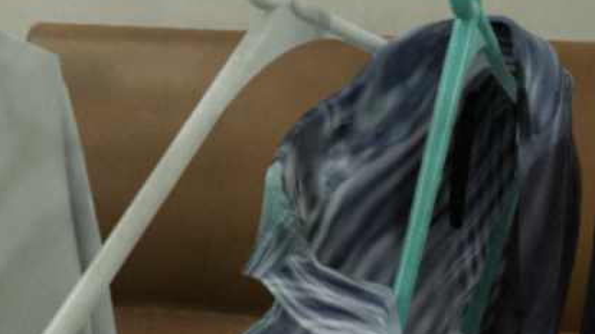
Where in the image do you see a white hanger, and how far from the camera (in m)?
(291, 12), 0.387 m

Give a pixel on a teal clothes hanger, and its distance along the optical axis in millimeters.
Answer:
(464, 35), 362 millimeters

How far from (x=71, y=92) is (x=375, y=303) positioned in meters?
1.832

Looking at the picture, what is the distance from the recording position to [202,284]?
207.0 centimetres

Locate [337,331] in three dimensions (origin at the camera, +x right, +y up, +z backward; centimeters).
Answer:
(0.9, -3.7, -28.0)

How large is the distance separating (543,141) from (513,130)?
0.176 m

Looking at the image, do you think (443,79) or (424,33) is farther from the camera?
(424,33)

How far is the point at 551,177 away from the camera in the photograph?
44.4 cm

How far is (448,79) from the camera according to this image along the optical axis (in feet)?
1.153

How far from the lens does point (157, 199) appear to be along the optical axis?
0.332 meters

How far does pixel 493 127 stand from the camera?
0.581 m

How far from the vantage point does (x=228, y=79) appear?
357 mm

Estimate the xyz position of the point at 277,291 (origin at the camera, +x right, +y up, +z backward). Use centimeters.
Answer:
(-0.5, -2.9, -29.2)

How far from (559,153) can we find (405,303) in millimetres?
169

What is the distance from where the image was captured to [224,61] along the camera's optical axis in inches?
81.14

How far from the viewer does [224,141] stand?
202.9cm

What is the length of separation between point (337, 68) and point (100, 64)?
393mm
